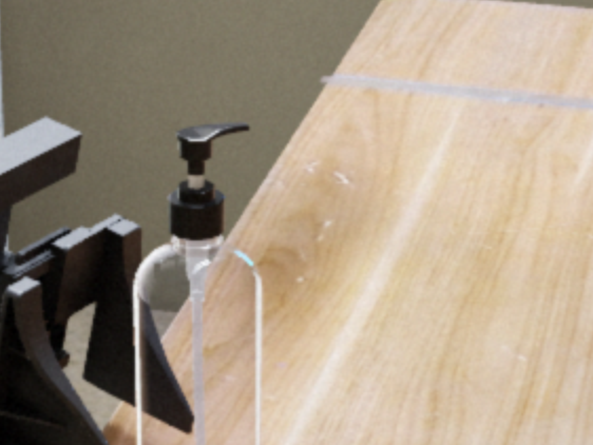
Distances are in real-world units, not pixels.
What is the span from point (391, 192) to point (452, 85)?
219mm

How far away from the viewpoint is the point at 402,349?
5.721 ft

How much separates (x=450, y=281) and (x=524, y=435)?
21.7 centimetres

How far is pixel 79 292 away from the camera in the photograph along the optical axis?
1.596m

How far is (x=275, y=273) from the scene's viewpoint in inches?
72.68

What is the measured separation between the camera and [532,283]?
1.834m

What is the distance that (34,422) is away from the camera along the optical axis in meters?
1.553

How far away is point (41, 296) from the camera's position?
5.007 feet

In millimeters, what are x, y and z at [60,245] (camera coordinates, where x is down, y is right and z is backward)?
(13, -132, -1567)

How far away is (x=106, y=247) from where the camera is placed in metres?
1.600

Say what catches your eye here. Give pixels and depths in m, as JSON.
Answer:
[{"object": "clear dispenser bottle", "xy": [193, 323], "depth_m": 1.500}]

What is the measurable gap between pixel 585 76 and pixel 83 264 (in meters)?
0.704

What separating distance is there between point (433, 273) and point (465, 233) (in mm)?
70

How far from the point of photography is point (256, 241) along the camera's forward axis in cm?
189.3

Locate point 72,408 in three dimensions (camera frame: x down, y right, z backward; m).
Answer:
(0.101, -0.122, -1.533)
